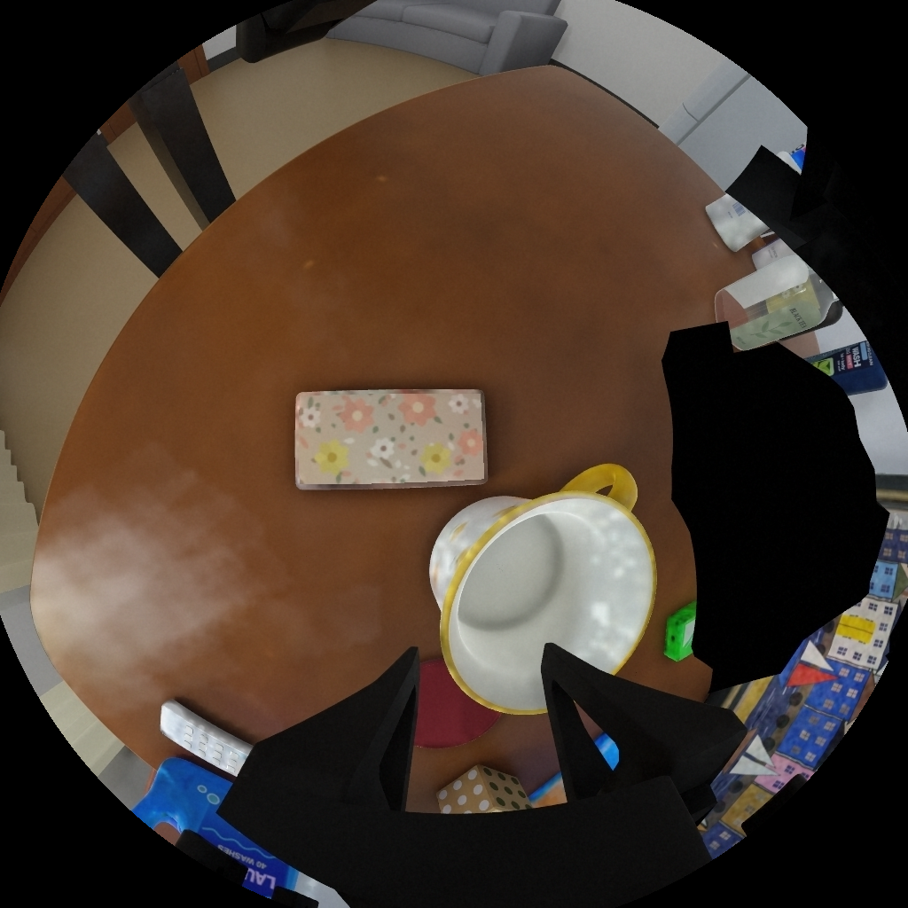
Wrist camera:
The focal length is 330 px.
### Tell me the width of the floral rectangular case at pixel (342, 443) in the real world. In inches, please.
approx. 2.1 inches

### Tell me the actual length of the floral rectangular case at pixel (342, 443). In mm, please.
approx. 105 millimetres

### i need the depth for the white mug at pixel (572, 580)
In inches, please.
approx. 7.3 inches

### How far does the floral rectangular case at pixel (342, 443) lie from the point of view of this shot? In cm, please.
approx. 17.0 centimetres

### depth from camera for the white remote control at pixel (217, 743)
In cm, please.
approx. 13.5 centimetres

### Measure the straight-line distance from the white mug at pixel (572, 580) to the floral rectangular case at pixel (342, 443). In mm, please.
approx. 157 millimetres

